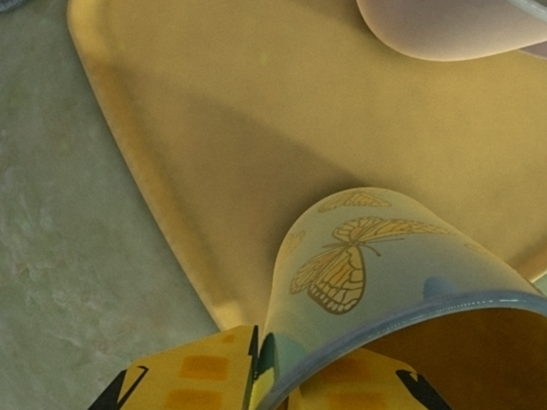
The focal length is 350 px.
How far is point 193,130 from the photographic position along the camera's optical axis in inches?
6.37

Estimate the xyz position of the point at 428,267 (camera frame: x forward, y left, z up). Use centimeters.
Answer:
(6.1, -3.0, -1.2)

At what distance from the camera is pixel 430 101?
154 mm

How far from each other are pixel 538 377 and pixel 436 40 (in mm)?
108

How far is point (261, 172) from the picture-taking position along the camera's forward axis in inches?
6.46

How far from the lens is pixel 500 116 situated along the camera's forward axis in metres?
0.153

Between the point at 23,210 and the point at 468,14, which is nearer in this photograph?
the point at 468,14

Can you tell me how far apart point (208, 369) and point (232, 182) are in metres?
0.112

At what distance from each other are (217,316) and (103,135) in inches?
4.46

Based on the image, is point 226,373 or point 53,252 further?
point 53,252

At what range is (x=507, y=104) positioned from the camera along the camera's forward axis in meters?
0.151

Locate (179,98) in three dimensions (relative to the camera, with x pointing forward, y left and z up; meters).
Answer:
(0.159, 0.046, 0.053)

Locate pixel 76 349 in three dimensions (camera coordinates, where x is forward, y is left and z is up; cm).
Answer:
(19.4, 13.4, -9.8)

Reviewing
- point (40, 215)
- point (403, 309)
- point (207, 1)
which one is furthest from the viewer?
point (40, 215)

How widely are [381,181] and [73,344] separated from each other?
0.716 feet

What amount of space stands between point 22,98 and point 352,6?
0.639 feet

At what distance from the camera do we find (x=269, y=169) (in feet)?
0.537

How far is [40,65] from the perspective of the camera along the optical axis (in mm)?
161

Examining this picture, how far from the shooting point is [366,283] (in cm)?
6.3

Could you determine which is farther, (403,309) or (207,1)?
(207,1)

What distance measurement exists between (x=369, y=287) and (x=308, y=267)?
1.18 inches

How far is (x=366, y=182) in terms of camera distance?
163 mm

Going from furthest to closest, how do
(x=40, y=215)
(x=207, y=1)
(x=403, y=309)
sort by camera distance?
(x=40, y=215) > (x=207, y=1) > (x=403, y=309)
